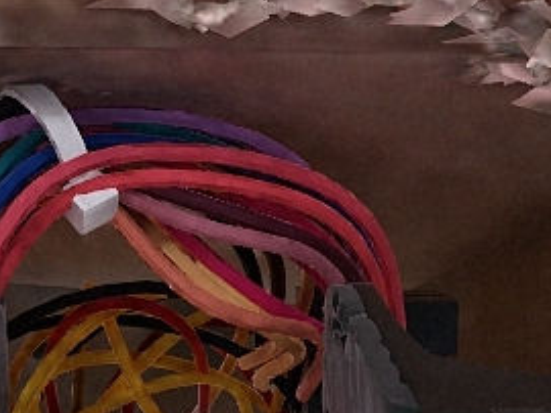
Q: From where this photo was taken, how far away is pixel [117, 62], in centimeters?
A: I'd estimate 11.8 centimeters.
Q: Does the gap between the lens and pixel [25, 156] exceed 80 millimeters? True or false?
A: true
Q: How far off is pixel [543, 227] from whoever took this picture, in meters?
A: That's 0.197 meters.
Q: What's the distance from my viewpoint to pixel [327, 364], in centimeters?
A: Close to 12.3 centimeters.
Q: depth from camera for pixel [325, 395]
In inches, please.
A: I'd estimate 4.9 inches.
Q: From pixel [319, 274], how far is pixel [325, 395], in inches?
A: Somewhere around 0.7 inches.
